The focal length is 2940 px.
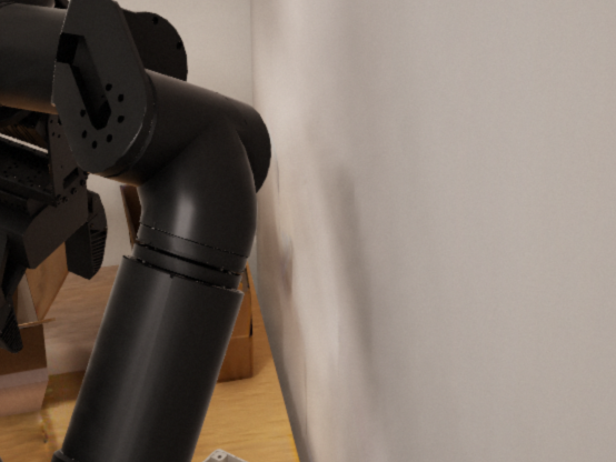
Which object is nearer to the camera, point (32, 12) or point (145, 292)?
point (145, 292)

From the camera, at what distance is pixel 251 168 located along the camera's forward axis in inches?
77.28

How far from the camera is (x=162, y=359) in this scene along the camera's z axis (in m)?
1.900

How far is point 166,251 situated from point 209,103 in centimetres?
10.3

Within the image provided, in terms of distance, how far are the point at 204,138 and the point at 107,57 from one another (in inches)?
3.26

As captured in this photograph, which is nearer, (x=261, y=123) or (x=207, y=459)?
(x=261, y=123)

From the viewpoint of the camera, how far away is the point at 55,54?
6.632ft

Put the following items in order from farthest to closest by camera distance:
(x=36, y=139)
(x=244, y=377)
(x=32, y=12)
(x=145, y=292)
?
(x=244, y=377) > (x=36, y=139) > (x=32, y=12) > (x=145, y=292)

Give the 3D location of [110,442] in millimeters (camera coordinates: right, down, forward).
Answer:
(-128, 137, 1903)

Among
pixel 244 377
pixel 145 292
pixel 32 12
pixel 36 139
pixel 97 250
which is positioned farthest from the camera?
pixel 244 377

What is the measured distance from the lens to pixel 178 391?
1.906 metres

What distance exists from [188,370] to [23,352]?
0.602m

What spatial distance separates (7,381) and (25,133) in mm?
356

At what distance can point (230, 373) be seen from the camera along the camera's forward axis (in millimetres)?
2593

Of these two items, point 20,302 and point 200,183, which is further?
point 20,302

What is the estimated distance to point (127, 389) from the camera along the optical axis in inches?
74.87

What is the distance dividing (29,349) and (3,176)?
0.882 feet

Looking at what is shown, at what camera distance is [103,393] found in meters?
1.909

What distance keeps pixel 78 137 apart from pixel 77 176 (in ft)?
1.061

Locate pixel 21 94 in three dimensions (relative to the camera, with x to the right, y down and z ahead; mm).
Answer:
(-201, -96, 2063)

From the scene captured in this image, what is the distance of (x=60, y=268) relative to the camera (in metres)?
2.463

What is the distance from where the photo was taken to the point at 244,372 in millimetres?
2596

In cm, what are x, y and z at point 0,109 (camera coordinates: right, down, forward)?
(-22.8, -9.0, 218.4)
